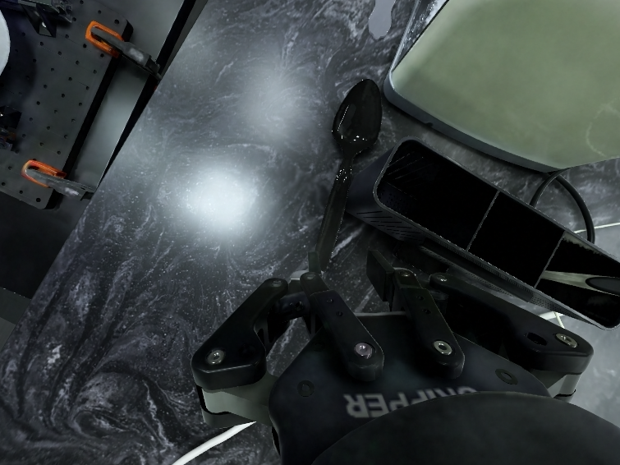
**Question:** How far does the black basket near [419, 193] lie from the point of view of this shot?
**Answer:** 25.8 centimetres.

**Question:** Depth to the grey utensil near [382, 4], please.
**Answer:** 25.7 centimetres.

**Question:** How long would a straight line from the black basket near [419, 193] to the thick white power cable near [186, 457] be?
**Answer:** 43.5 centimetres.

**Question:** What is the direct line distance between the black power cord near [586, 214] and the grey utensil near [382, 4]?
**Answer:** 38.1 centimetres.

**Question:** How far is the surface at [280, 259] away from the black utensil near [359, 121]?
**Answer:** 19.6 centimetres.

